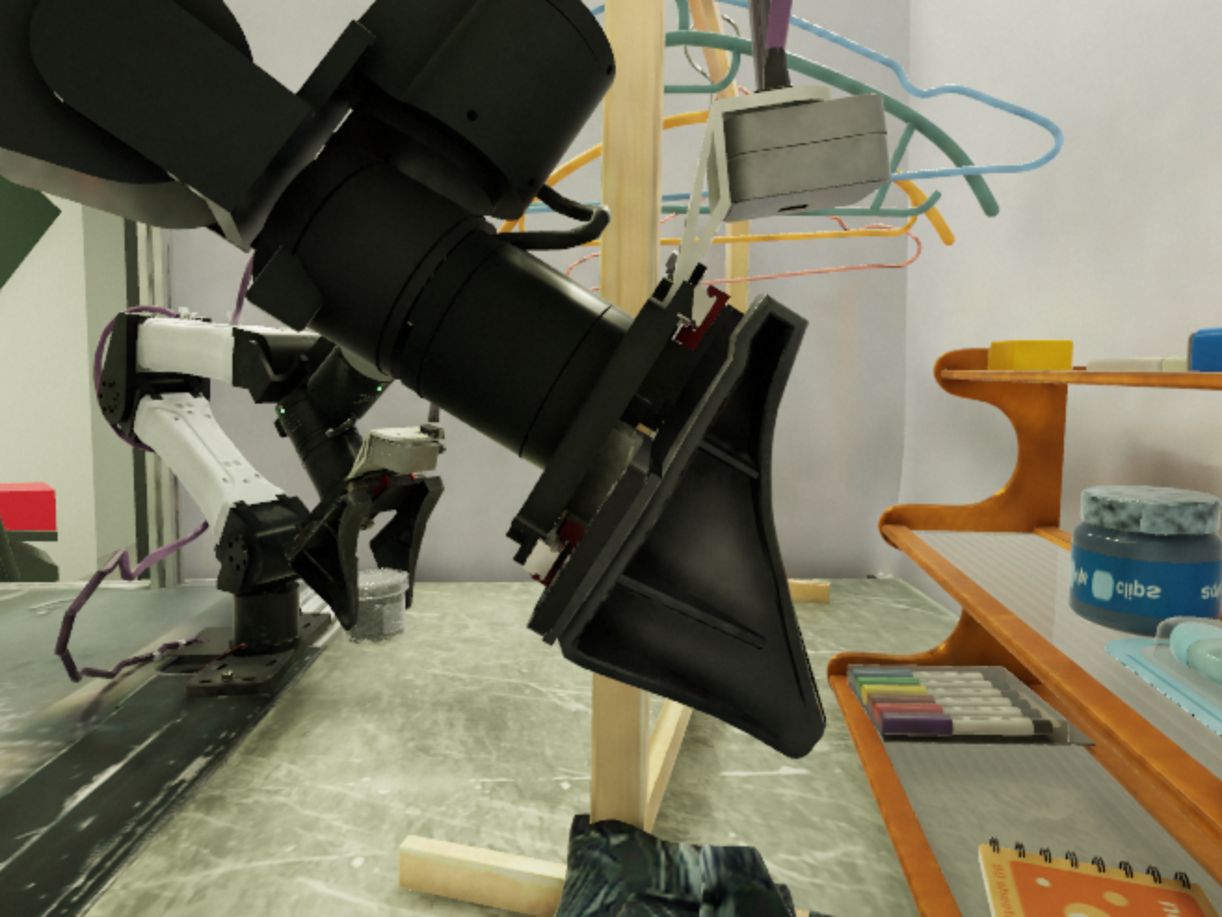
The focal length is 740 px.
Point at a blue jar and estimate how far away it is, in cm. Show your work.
Position in the image: (1131, 588)
Endpoints: (1141, 635), (1149, 534)
Span in the image = sqrt((1149 - 1141)**2 + (635 - 534)**2) = 101 px
Actual span ~ 5.2 cm
Depth = focal length * actual span / span in the image = 740 * 5.2 / 101 = 38.1 cm
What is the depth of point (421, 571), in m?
1.049
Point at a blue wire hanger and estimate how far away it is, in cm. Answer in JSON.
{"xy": [1055, 147], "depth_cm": 33.2}
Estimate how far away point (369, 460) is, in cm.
60.0
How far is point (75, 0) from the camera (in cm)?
17.0
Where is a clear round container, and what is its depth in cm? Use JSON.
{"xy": [389, 627], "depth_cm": 63.9}
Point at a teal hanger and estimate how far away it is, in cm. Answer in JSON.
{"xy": [914, 119], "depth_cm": 48.3}
